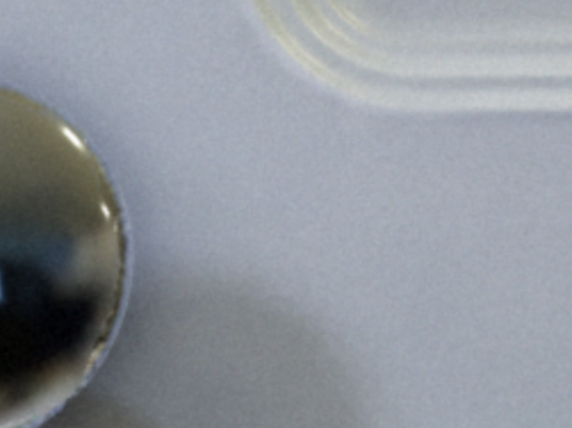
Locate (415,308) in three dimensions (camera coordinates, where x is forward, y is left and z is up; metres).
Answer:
(0.131, -0.012, -0.009)

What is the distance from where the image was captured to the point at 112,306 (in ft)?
0.360

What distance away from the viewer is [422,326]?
5.15 inches

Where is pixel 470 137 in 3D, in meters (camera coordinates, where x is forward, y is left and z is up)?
(0.134, -0.017, 0.007)

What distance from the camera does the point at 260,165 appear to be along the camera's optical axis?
0.435 ft

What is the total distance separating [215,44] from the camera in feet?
0.441

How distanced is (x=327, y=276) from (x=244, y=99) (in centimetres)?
1.8

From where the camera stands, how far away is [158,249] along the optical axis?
0.428 feet

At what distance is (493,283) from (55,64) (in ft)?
0.147

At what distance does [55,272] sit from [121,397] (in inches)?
0.92

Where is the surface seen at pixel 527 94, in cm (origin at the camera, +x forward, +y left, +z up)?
(13.7, -2.2, 1.1)

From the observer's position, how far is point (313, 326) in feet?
0.427

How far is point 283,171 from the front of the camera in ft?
0.435

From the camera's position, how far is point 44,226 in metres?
0.108

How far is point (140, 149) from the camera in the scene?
132 mm
